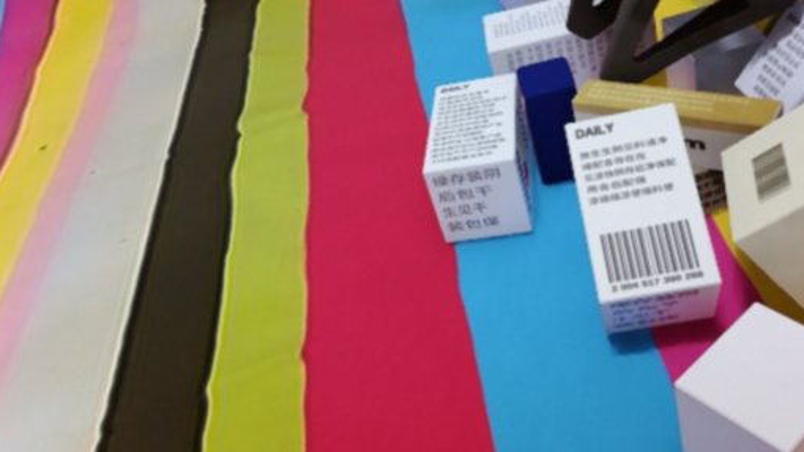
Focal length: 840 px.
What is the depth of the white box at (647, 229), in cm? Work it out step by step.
Actual size ≈ 7.8 cm
Endpoints: (624, 112), (666, 324)
Size in the image = sqrt((666 - 624)^2 + (324 - 112)^2) = 216 px
Distance from the camera = focal length * actual size / size in the image = 840 * 7.8 / 216 = 30.3 cm
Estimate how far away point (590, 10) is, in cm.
38.9
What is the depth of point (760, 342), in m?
0.243
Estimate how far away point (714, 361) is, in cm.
24.2
